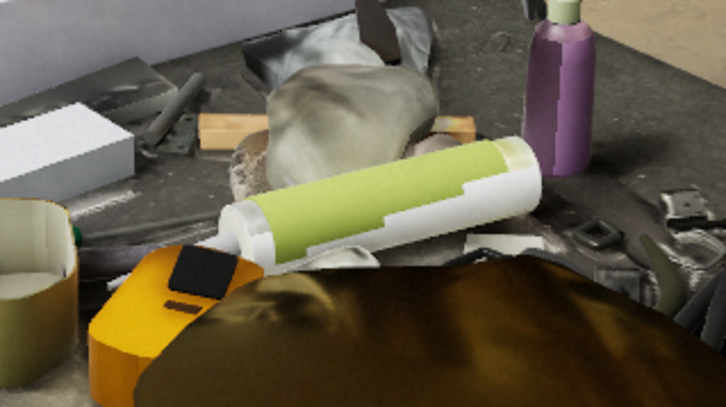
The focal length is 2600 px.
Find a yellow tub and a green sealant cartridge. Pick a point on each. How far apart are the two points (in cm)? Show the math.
Yellow tub: at (12, 335), depth ≈ 148.6 cm
Green sealant cartridge: at (297, 233), depth ≈ 159.3 cm
Offset across the image ≈ 18.0 cm
Depth offset = 159.3 − 148.6 = 10.7 cm
Straight-line distance = √(offset across the image² + depth offset²) = √(18.0² + 10.7²) = 20.9 cm
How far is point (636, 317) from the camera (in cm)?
142.8
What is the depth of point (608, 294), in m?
1.454
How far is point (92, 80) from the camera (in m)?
1.850
